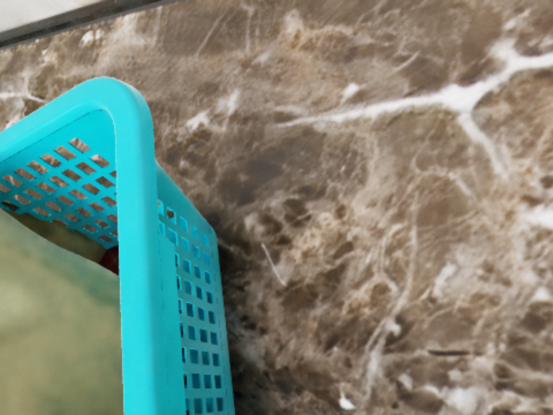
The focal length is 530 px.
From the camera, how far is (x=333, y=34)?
0.297 meters

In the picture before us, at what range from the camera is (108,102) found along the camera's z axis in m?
0.215

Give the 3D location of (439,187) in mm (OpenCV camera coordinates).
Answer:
(74, -9, 245)

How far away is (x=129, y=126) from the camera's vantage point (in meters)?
0.205

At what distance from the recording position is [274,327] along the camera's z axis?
10.70 inches

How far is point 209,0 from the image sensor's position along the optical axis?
0.358 meters

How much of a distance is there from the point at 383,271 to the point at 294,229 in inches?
2.10

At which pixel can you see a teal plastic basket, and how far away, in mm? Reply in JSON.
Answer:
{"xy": [116, 136], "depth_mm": 207}

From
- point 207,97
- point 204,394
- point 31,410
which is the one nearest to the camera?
point 31,410

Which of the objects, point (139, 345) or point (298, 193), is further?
point (298, 193)

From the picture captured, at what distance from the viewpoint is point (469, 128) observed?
24.5 centimetres

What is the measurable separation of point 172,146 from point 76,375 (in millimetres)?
164

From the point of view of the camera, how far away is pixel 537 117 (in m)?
0.231

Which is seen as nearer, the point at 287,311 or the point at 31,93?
the point at 287,311

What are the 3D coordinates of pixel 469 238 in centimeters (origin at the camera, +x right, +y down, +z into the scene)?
(8.3, 1.3, 23.3)

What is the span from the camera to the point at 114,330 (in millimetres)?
249

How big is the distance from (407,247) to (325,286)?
1.74 inches

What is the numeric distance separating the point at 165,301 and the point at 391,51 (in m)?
0.174
